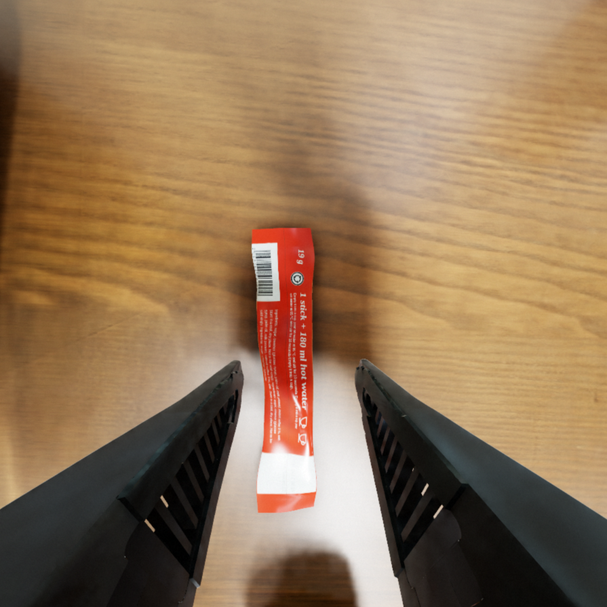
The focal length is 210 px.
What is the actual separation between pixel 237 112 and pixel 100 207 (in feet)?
0.299

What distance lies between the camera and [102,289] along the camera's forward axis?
118mm

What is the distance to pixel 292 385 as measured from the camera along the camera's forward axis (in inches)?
4.10

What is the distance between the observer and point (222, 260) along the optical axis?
0.119 m

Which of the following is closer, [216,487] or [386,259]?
[216,487]

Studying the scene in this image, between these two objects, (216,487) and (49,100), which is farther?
(49,100)

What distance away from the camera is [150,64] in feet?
0.384

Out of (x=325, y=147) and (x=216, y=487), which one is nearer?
(x=216, y=487)

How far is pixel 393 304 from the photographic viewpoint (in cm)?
12.0

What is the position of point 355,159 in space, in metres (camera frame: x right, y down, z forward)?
(0.030, -0.081, 0.119)

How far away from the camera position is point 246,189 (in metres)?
0.118

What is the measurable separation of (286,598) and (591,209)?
0.958 feet

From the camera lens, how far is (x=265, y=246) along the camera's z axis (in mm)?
112

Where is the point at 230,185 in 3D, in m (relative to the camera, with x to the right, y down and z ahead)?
(-0.040, -0.065, 0.118)

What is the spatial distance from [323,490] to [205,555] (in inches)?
3.09

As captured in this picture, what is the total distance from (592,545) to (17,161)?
0.783 feet

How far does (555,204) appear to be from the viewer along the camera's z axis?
12.0cm
